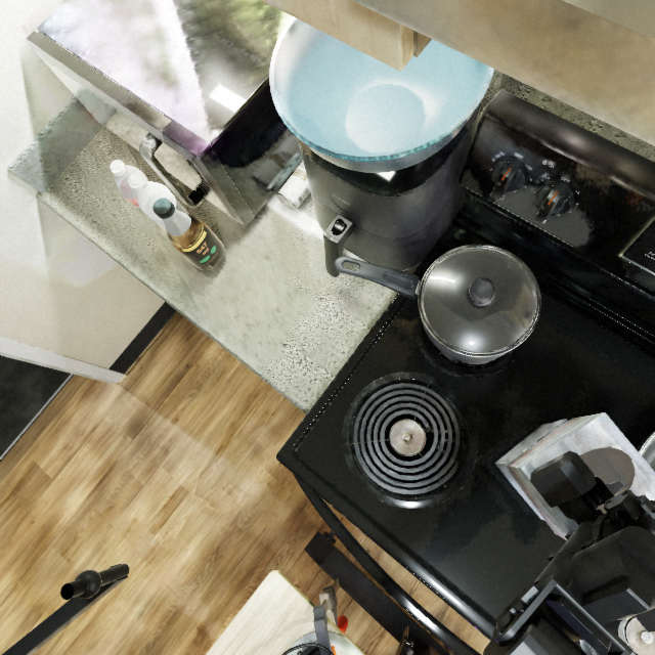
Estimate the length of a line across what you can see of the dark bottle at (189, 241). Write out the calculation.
True span ≈ 7.7 cm
Edges: (179, 252), (206, 225)
Span in the image = √((206 − 179)² + (252 − 225)²) = 38 px
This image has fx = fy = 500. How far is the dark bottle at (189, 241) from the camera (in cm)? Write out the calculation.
Distance = focal length × true span ÷ span in the image = 500 × 7.7 ÷ 38 = 101.3 cm
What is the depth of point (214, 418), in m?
1.871
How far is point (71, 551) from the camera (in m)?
1.826
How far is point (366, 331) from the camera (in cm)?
98.9
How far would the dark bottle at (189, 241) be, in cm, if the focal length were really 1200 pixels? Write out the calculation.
Distance = focal length × true span ÷ span in the image = 1200 × 7.7 ÷ 38 = 243.2 cm
